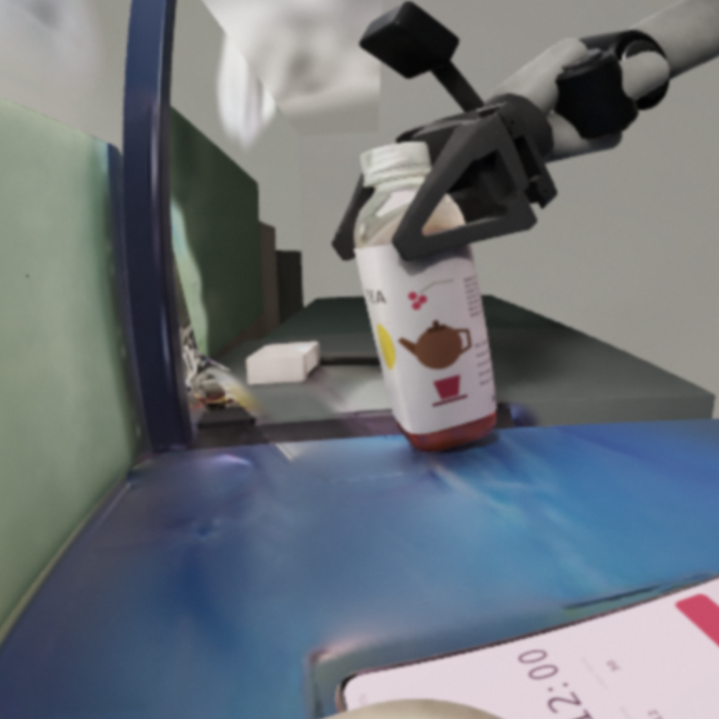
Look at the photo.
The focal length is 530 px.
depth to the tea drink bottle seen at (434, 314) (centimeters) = 28.3
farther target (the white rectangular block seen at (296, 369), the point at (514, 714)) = white rectangular block seen at (296, 369)
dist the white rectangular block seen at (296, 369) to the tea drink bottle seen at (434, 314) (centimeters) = 25.4
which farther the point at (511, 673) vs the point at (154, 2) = point at (154, 2)
